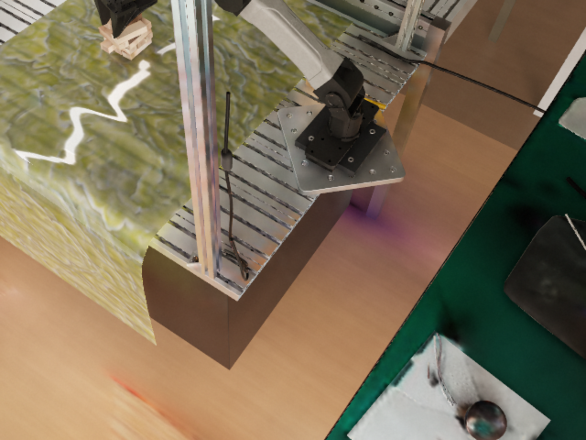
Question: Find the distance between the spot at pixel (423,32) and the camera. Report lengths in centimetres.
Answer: approx. 138.7 centimetres

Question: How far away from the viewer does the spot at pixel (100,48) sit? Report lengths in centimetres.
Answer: approx. 133.2 centimetres

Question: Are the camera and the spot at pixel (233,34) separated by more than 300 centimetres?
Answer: no

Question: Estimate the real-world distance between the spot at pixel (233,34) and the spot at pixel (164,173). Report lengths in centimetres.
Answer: approx. 44.2 centimetres

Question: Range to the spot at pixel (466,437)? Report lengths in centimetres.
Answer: approx. 92.2 centimetres

